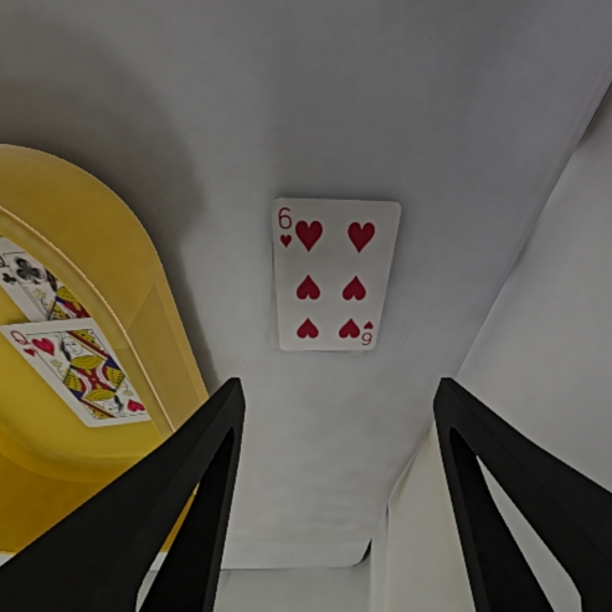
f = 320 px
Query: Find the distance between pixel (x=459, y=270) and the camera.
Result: 159 millimeters from the camera.
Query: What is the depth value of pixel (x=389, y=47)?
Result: Somewhere near 114 millimeters.
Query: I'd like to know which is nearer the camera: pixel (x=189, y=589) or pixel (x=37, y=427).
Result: pixel (x=189, y=589)
